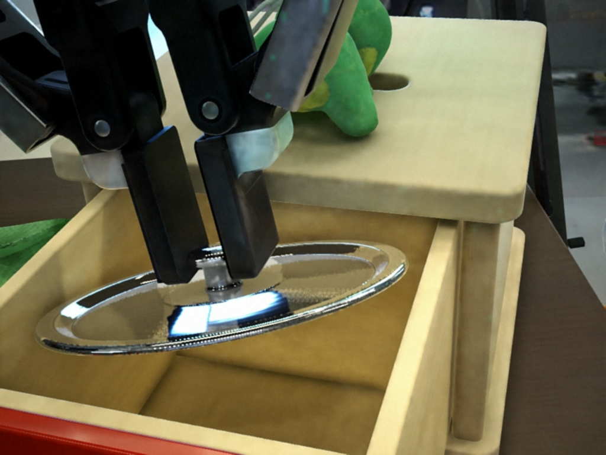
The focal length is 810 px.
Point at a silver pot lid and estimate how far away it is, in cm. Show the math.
Pixel: (138, 300)
Edges: (35, 329), (405, 255)
Span in the image = √((405 - 35)² + (329 - 255)²) = 377 px
Actual span ≈ 9.6 cm
Depth = focal length · actual span / span in the image = 810 · 9.6 / 377 = 20.6 cm
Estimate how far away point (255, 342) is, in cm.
30.0
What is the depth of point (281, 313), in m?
0.18
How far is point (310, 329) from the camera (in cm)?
28.9
